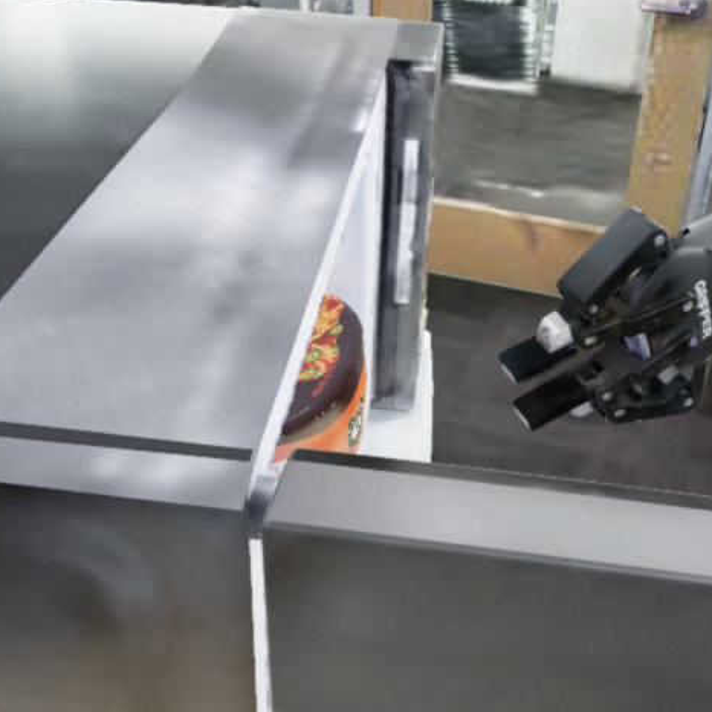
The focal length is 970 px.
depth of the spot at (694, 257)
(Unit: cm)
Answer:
50.6 centimeters
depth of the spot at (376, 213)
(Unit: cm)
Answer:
58.6 centimeters
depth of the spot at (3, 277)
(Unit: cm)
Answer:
33.0 centimeters
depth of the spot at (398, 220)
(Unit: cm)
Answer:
59.0 centimeters
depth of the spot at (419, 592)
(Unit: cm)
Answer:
24.5 centimeters
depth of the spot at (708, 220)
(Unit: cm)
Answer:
52.5 centimeters
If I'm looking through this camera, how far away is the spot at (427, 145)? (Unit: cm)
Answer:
56.1 centimeters
